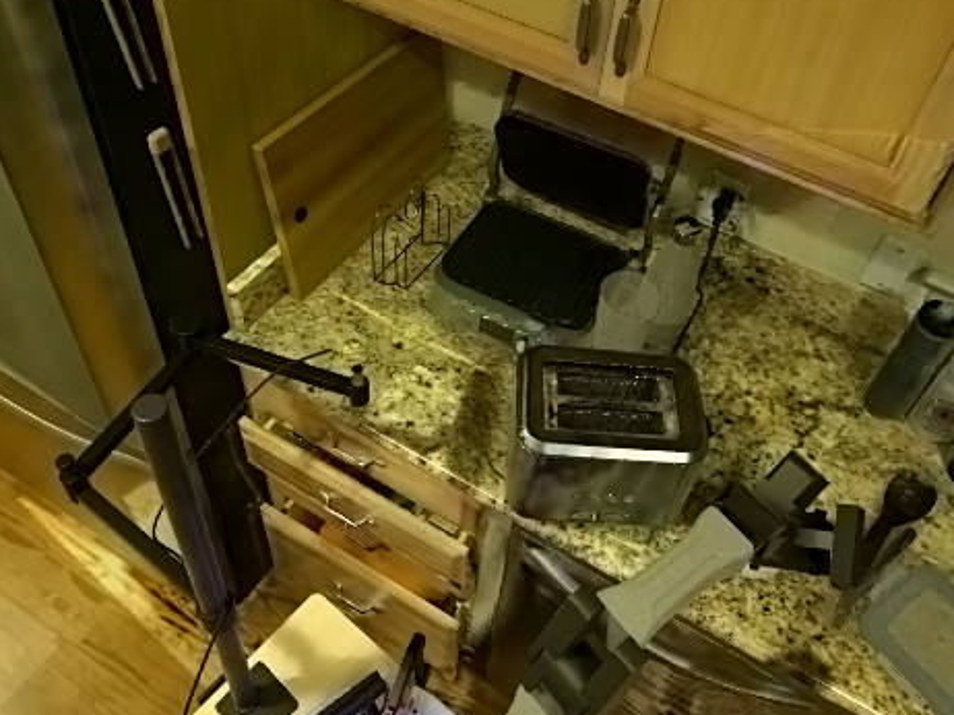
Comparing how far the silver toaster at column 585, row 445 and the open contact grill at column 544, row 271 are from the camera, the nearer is the silver toaster.
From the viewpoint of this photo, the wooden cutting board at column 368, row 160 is 1.5 m away.
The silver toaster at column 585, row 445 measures 0.3 m across.
